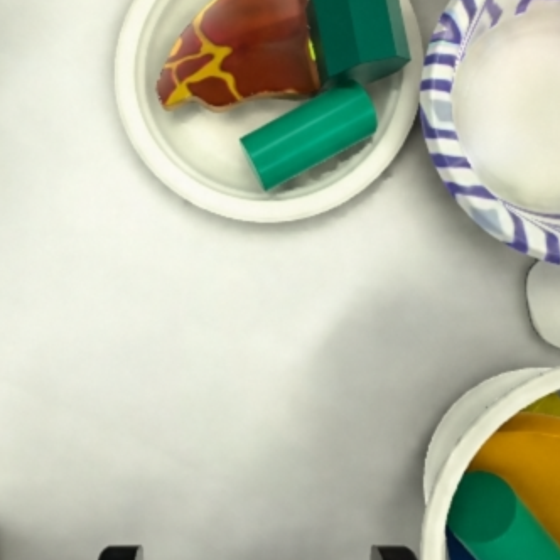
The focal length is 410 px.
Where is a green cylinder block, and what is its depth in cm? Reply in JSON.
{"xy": [292, 150], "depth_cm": 18.9}
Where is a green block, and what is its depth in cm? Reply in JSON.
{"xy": [346, 22], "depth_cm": 17.8}
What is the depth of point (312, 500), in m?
0.218
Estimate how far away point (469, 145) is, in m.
0.211
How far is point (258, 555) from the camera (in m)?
0.219
